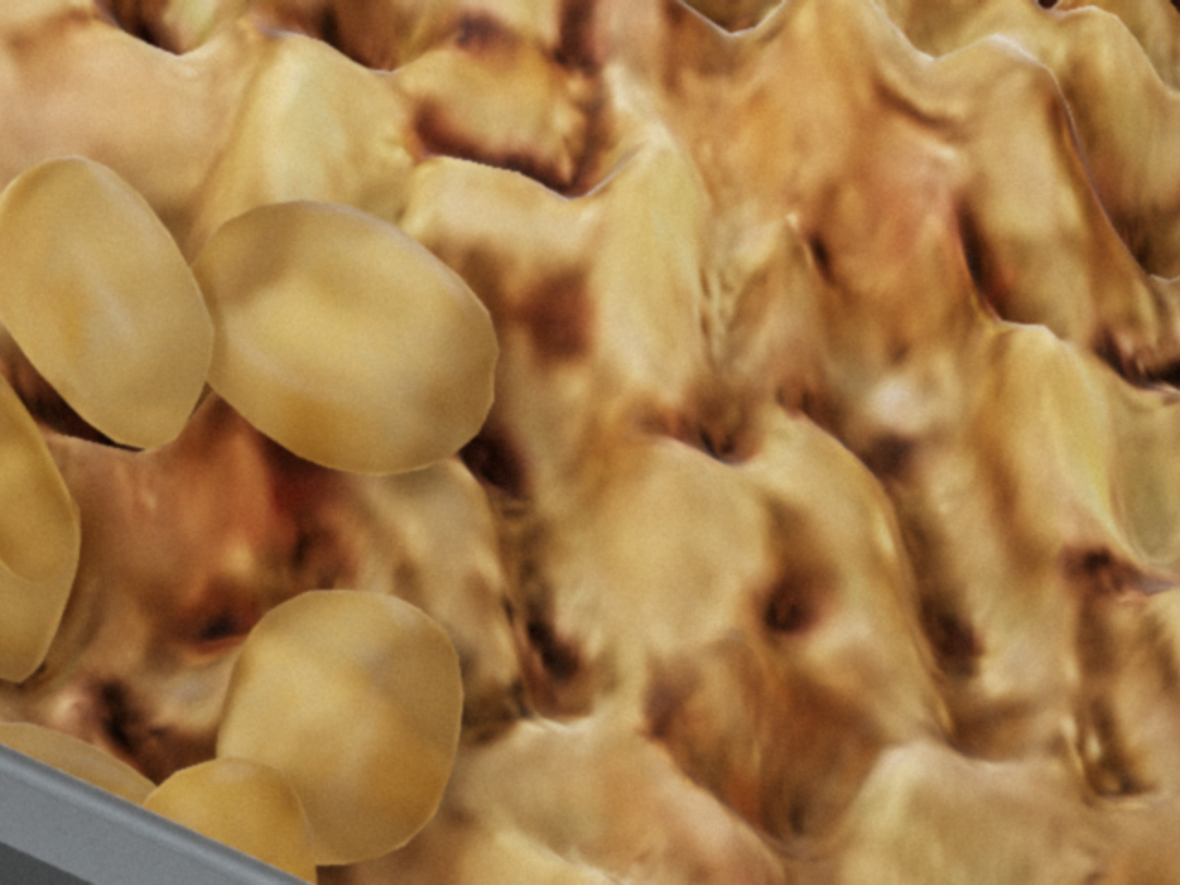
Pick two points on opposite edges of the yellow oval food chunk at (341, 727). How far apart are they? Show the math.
Real size ~ 2.6 cm
Endpoints: (223, 701), (455, 752)
Size in the image = sqrt((455 - 223)**2 + (752 - 701)**2) = 238 px
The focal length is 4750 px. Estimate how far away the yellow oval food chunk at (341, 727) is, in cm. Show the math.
Distance from the camera = focal length * real size / size in the image = 4750 * 2.6 / 238 = 51.9 cm
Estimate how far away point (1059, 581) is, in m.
0.538
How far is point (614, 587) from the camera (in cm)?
52.3
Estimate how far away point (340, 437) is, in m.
0.501
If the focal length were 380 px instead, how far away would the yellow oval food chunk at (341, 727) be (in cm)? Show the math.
Distance from the camera = focal length * real size / size in the image = 380 * 2.6 / 238 = 4.2 cm
